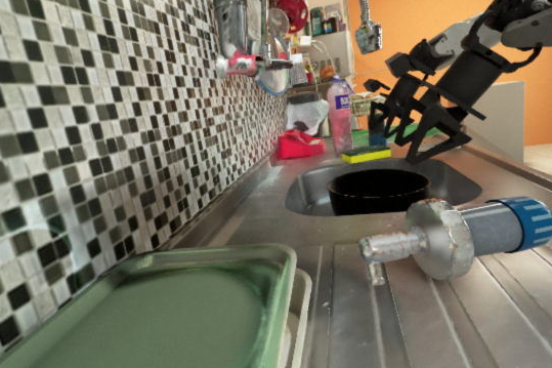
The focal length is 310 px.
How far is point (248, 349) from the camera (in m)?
0.197
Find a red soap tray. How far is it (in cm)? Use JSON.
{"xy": [288, 150], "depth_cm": 107.5}
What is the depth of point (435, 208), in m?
0.286
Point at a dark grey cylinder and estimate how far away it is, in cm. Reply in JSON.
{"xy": [234, 9], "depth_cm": 63.3}
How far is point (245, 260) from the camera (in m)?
0.311
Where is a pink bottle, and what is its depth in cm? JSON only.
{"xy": [343, 135], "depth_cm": 91.3}
